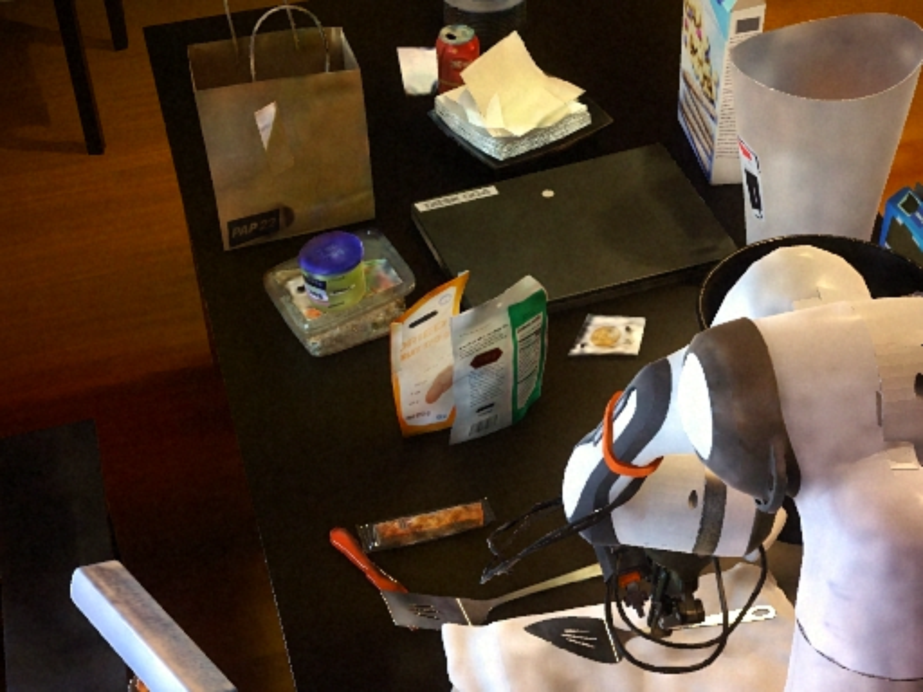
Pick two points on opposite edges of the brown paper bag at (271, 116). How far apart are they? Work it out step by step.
Physical size ≈ 21.9 cm
Opposite edges: (202, 130), (363, 98)
Size in the image = √((363 − 202)² + (130 − 98)²) = 164 px
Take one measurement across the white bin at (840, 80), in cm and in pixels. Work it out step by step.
Physical size ≈ 20.7 cm
Opposite edges: (737, 130), (904, 125)
Size in the image = √((904 − 737)² + (130 − 125)²) = 167 px
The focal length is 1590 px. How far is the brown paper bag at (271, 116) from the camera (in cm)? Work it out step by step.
Distance = focal length × physical size ÷ size in the image = 1590 × 21.9 ÷ 164 = 212.3 cm
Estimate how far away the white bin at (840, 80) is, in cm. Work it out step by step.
Distance = focal length × physical size ÷ size in the image = 1590 × 20.7 ÷ 167 = 197.1 cm
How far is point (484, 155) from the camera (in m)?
2.389
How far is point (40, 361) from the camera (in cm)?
324.8
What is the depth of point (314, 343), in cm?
203.2
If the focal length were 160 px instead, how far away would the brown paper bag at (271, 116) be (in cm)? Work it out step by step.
Distance = focal length × physical size ÷ size in the image = 160 × 21.9 ÷ 164 = 21.4 cm
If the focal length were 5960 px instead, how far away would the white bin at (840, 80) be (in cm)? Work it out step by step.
Distance = focal length × physical size ÷ size in the image = 5960 × 20.7 ÷ 167 = 738.8 cm
